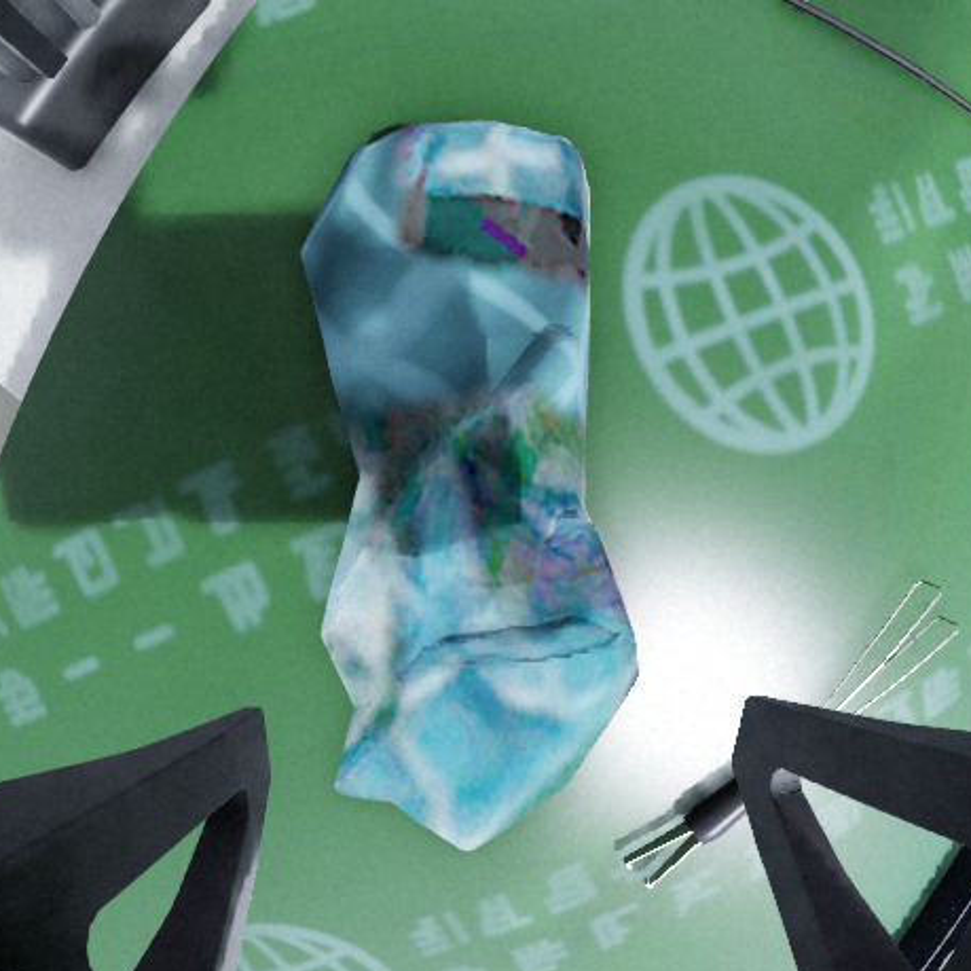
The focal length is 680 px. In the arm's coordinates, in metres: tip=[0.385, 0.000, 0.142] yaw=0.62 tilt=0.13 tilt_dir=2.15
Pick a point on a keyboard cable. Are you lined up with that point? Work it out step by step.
Keyboard cable: pixel (883, 49)
Going straight down, the gripper lands at: (478, 620)
Gap right in the image ~ 0.137 m
Gap up in the image ~ 0.182 m
Image right, in the arm's axes = (cos(yaw), sin(yaw)) = (cos(0.62), sin(0.62)) = (0.814, 0.581)
Image up, in the arm's axes = (-sin(yaw), cos(yaw)) = (-0.581, 0.814)
Move = gap right * image right + gap up * image up = 0.137 * (0.814, 0.581) + 0.182 * (-0.581, 0.814) = (0.006, 0.228) m
Goal = tip + move = (0.385, 0.000) + (0.006, 0.228) = (0.391, 0.228) m
Length of the move = sqrt(0.006**2 + 0.228**2) = 0.228 m
Lined up (within 0.02 m)? 0.228 >= 0.02, so no
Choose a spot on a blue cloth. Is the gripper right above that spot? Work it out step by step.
Blue cloth: pixel (411, 233)
Going straight down, the gripper lands at: (478, 620)
Gap right in the image ~ -0.017 m
Gap up in the image ~ 0.098 m
Image right, in the arm's axes = (cos(yaw), sin(yaw)) = (cos(0.62), sin(0.62)) = (0.814, 0.581)
Image up, in the arm's axes = (-sin(yaw), cos(yaw)) = (-0.581, 0.814)
Move = gap right * image right + gap up * image up = -0.017 * (0.814, 0.581) + 0.098 * (-0.581, 0.814) = (-0.071, 0.070) m
Goal = tip + move = (0.385, 0.000) + (-0.071, 0.070) = (0.314, 0.070) m
Length of the move = sqrt((-0.071)**2 + 0.070**2) = 0.100 m
Lined up (within 0.02 m)? 0.100 >= 0.02, so no
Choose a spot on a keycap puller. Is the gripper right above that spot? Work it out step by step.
Keycap puller: pixel (722, 811)
Going straight down, the gripper lands at: (478, 620)
Gap right in the image ~ 0.076 m
Gap up in the image ~ -0.063 m
Image right, in the arm's axes = (cos(yaw), sin(yaw)) = (cos(0.62), sin(0.62)) = (0.814, 0.581)
Image up, in the arm's axes = (-sin(yaw), cos(yaw)) = (-0.581, 0.814)
Move = gap right * image right + gap up * image up = 0.076 * (0.814, 0.581) + (-0.063) * (-0.581, 0.814) = (0.098, -0.007) m
Goal = tip + move = (0.385, 0.000) + (0.098, -0.007) = (0.483, -0.007) m
Length of the move = sqrt(0.098**2 + (-0.007)**2) = 0.098 m
Lined up (within 0.02 m)? 0.098 >= 0.02, so no
